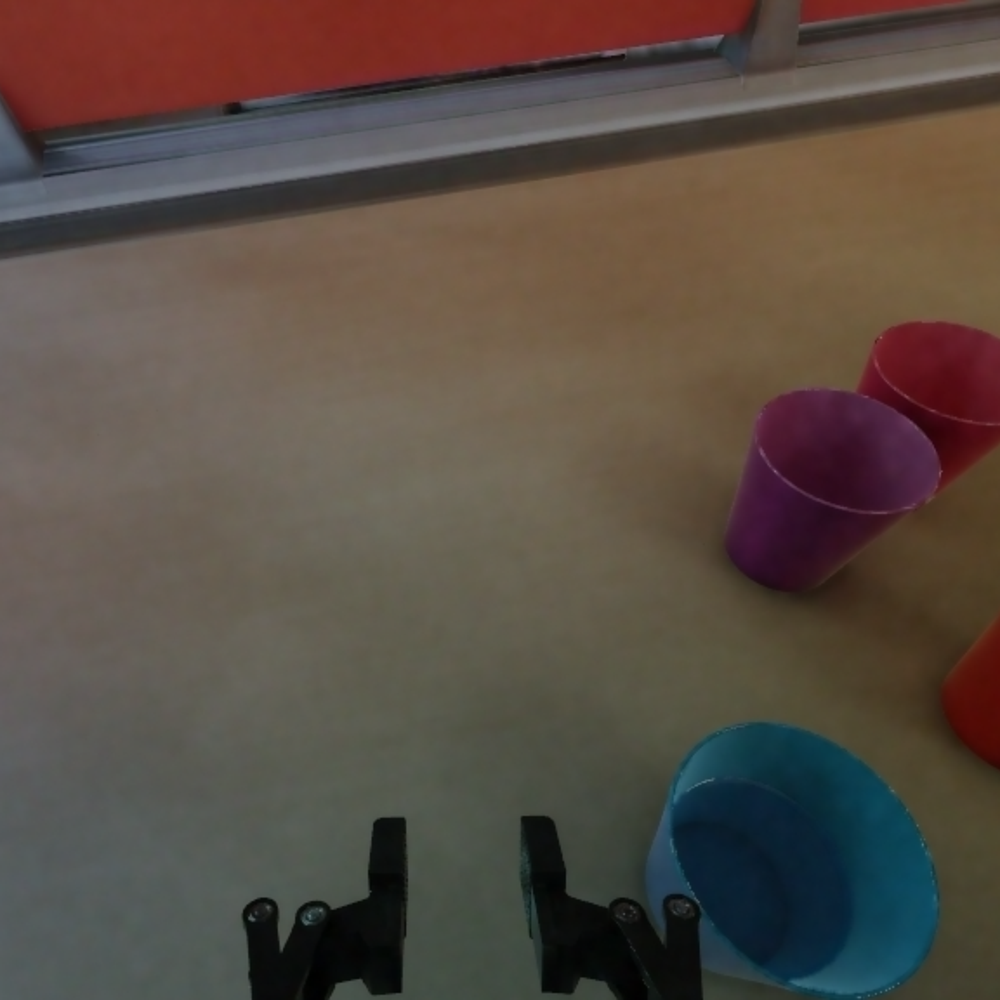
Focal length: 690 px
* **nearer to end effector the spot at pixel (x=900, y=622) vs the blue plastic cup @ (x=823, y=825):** blue plastic cup @ (x=823, y=825)
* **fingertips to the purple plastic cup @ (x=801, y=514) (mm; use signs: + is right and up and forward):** [152, 46, 147]
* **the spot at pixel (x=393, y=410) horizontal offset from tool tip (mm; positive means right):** -30
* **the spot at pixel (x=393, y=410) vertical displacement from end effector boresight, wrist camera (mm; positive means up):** 73
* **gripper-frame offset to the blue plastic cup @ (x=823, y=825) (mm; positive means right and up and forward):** [130, -45, 67]
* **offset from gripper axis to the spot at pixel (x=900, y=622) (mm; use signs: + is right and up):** [223, -16]
